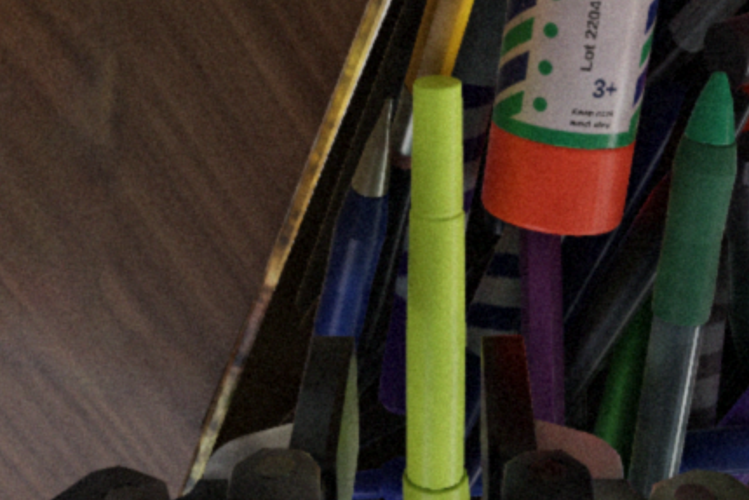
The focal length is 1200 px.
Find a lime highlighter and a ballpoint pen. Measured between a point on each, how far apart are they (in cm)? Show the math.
Lime highlighter: pixel (432, 175), depth ≈ 20.6 cm
Ballpoint pen: pixel (678, 260), depth ≈ 21.3 cm
Difference in the image plane ≈ 4.6 cm
Depth difference = 21.3 − 20.6 = 0.7 cm
Straight-line distance = √(difference in the image plane² + depth difference²) = √(4.6² + 0.7²) = 4.7 cm
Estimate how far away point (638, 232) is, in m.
0.226
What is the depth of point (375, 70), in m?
0.278
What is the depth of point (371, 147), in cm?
21.8
